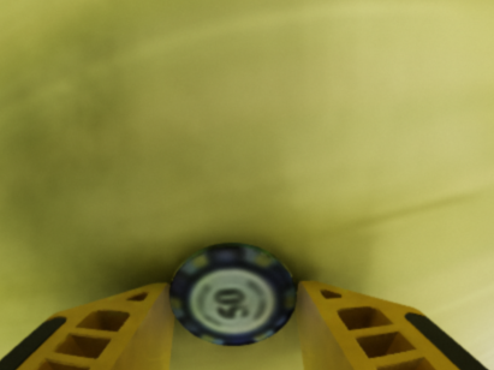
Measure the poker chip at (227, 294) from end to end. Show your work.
Physical size ~ 3.9 cm
Edges: (169, 294), (296, 294)
Size in pixels = 296 - 169 = 127 px
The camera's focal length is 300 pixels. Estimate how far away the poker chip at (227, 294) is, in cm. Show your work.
Distance = focal length * physical size / size in pixels = 300 * 3.9 / 127 = 9.2 cm
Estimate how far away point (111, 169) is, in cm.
7.7
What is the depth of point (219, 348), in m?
0.105
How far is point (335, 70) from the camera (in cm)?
6.8
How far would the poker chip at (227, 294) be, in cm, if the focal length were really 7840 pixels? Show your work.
Distance = focal length * physical size / size in pixels = 7840 * 3.9 / 127 = 240.8 cm
